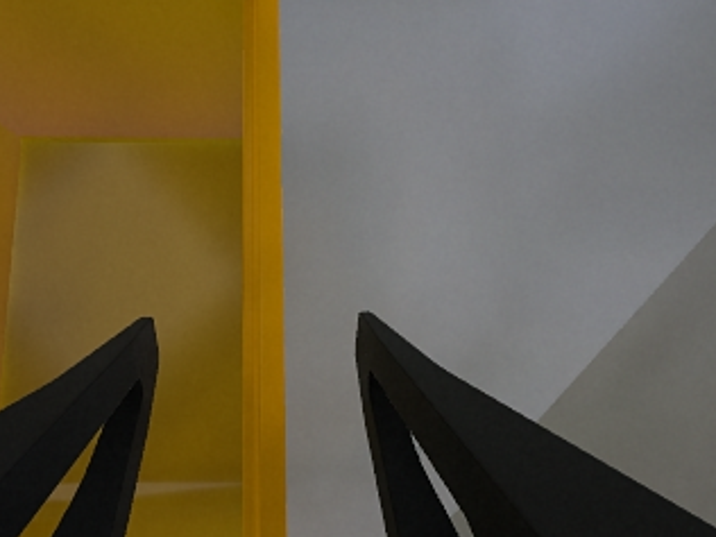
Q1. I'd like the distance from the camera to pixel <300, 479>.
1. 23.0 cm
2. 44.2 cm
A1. 1.

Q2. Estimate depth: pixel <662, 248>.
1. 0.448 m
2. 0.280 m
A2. 2.

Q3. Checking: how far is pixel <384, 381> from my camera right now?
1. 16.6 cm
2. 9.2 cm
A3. 2.

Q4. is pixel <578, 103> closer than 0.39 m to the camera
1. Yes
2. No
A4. 1.

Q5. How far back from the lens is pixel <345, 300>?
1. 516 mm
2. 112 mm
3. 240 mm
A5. 3.

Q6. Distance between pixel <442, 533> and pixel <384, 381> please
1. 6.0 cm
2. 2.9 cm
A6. 2.

